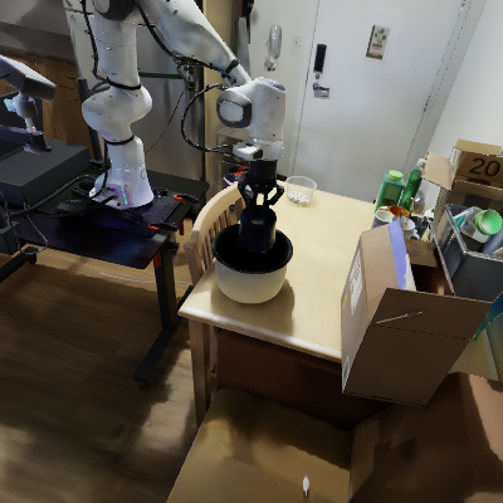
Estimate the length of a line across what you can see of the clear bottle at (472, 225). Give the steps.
Actual size ≈ 8.5 cm
Endpoints: (466, 210), (480, 242)
Size in pixels = √((480 - 466)² + (242 - 210)²) = 35 px
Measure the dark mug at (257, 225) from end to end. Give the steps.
Actual size ≈ 13.1 cm
Endpoints: (255, 252), (259, 205)
Size in pixels = √((259 - 255)² + (252 - 205)²) = 47 px
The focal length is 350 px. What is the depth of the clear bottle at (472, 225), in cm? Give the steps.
Distance from the camera = focal length × actual size / size in pixels = 350 × 8.5 / 35 = 85.0 cm
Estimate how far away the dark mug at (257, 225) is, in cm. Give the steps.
Distance from the camera = focal length × actual size / size in pixels = 350 × 13.1 / 47 = 97.6 cm
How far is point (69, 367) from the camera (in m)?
1.640
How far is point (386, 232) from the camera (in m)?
0.910
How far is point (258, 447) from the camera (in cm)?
102.1
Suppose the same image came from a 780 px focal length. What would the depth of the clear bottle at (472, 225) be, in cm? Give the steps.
Distance from the camera = focal length × actual size / size in pixels = 780 × 8.5 / 35 = 189.4 cm
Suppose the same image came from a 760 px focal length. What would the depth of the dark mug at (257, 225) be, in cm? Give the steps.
Distance from the camera = focal length × actual size / size in pixels = 760 × 13.1 / 47 = 211.8 cm
